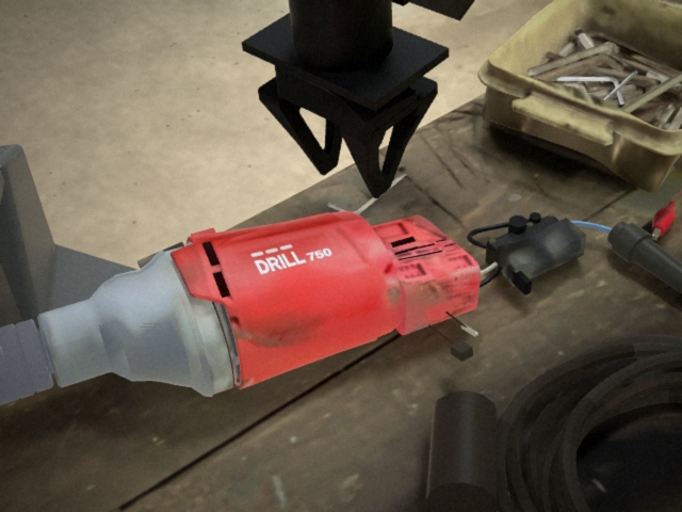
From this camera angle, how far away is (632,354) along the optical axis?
1.692 ft

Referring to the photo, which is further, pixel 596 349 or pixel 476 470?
pixel 596 349

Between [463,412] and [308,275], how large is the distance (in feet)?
0.344

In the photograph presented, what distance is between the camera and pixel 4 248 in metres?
1.015

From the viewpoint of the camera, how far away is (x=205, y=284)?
49.6 centimetres

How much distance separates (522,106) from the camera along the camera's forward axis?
64.6cm

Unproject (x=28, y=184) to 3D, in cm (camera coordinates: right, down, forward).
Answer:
(-34.3, -7.9, 107.8)

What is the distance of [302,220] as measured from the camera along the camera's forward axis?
546 mm

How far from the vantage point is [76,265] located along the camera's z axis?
46.02 inches

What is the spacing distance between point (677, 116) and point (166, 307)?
39.2 centimetres

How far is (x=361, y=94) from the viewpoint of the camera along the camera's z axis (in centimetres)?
52.8

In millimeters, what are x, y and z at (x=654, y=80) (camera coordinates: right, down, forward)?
(228, -127, 714)

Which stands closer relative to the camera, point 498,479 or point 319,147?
point 498,479

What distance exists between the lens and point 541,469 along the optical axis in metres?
0.478

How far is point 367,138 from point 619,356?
0.180m

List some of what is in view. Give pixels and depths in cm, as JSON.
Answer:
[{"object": "hex key", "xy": [572, 68], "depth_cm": 71.6}, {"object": "black trigger switch", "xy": [521, 261], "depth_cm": 57.1}, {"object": "red drill motor housing", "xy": [313, 264], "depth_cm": 51.2}]

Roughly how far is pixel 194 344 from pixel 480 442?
0.147 meters

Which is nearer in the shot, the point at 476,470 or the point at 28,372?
the point at 476,470
